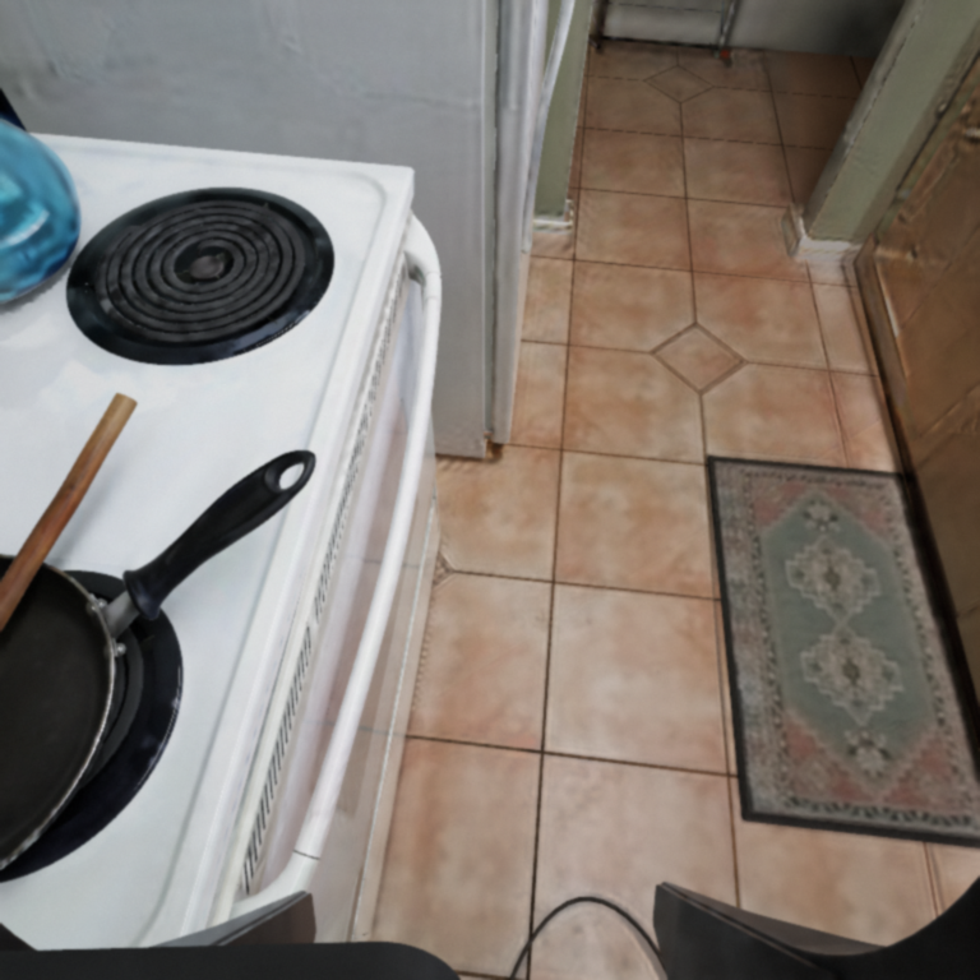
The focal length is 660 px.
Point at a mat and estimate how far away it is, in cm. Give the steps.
Pixel: (798, 550)
Edges: (829, 467), (865, 834)
Size in the image = sqrt((865 - 829)^2 + (834 - 467)^2) = 369 px
Physical size ≈ 79.9 cm
Depth = focal length * physical size / size in the image = 660 * 79.9 / 369 = 142.9 cm
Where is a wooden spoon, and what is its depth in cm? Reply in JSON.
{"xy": [21, 581], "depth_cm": 40.5}
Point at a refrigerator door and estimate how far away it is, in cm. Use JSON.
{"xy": [530, 27], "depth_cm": 78.3}
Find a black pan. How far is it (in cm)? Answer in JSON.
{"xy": [56, 719], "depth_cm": 40.2}
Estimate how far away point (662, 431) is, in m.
1.653
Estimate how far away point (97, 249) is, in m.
0.638
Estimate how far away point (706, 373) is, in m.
1.757
